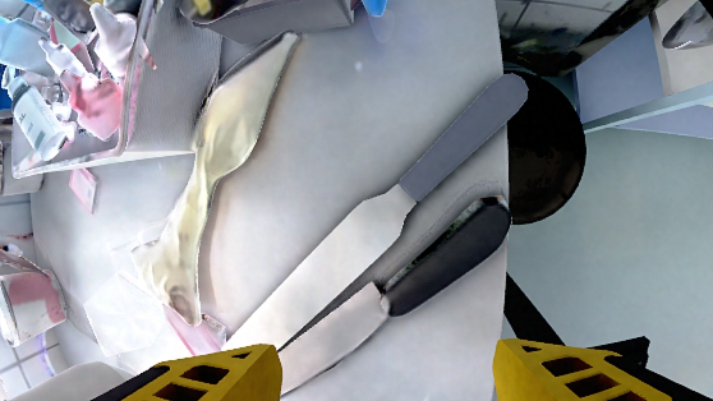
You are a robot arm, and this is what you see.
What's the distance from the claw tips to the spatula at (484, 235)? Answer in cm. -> roughly 14.8 cm
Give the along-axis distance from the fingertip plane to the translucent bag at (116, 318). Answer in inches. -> roughly 4.0 in
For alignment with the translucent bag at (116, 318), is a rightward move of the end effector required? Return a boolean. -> false
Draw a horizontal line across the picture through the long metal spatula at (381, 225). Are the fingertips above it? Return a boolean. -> false
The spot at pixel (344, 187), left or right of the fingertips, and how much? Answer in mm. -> 32 mm left
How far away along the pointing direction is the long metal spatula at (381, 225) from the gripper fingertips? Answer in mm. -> roughly 147 mm
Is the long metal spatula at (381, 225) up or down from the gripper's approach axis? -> down
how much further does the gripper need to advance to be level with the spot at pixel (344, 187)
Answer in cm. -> roughly 16.6 cm
